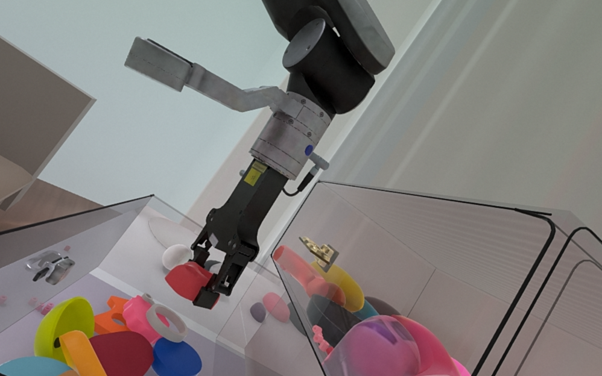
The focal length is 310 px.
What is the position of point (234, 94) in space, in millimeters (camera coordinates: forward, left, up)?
(270, 58, 81)

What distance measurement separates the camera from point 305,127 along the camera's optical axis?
0.300 m

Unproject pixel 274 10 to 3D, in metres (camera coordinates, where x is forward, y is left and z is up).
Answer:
(0.326, 0.028, 0.186)

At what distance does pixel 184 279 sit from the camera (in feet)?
0.946

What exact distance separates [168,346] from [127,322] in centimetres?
4.5

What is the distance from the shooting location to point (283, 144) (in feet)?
0.974

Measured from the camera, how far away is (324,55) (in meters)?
0.287

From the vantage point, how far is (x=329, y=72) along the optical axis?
0.976 ft

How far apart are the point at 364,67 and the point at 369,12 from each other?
0.052 metres

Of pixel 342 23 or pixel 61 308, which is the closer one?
pixel 61 308

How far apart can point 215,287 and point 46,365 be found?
0.398ft

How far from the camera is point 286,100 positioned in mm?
296

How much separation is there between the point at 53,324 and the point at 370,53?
0.321 meters

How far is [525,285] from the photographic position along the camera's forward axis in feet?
0.353

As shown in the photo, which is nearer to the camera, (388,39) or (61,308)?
(61,308)

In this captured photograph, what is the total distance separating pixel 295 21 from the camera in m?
0.324

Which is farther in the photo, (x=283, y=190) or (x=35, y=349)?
(x=283, y=190)
